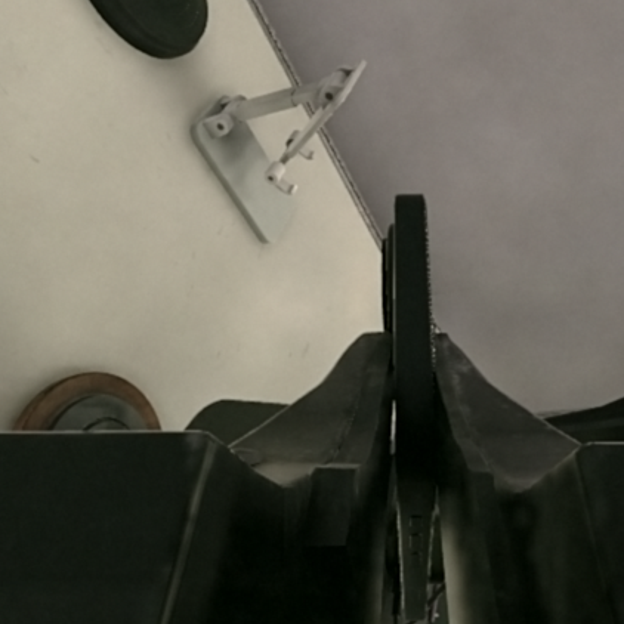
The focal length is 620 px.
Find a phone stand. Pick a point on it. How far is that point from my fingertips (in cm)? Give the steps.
Where the fingertips would meet: pixel (409, 330), depth ≈ 14.2 cm
Phone stand: pixel (224, 127), depth ≈ 45.7 cm
Forward = object depth - fingertip depth = 45.7 - 14.2 = 31.5 cm
Right of the fingertips ≈ -12.2 cm
Down from the fingertips ≈ -12.5 cm
Straight-line distance = sqrt(forward^2 + right^2 + down^2) = sqrt(31.5^2 + (-12.2)^2 + (-12.5)^2) = 36.0 cm
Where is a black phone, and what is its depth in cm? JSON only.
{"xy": [404, 240], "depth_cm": 13.7}
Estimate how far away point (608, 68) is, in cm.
57.2
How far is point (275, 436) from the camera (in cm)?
8.4
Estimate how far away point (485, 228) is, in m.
0.720
